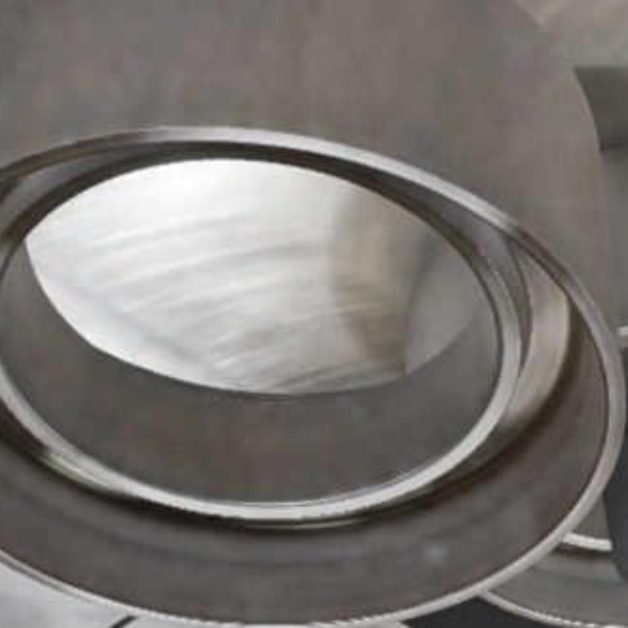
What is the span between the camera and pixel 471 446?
0.541 feet

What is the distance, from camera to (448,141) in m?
0.132

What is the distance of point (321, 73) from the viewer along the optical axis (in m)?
0.131

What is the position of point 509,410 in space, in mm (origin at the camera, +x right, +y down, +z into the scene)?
(20, 10, 166)

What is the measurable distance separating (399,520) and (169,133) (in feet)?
0.216

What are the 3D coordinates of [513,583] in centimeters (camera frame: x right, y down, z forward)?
(2.9, 4.0, 24.6)

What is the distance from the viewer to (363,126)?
128 millimetres

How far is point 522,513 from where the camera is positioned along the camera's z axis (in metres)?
0.166

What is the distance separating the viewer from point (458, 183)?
0.423 ft

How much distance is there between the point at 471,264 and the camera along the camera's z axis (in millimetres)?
147

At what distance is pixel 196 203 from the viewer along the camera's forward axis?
0.747 feet

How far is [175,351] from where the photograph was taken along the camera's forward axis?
25.0cm

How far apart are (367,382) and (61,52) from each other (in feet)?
0.416

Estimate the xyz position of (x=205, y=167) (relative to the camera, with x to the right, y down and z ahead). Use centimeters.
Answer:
(-1.5, -2.0, 22.3)
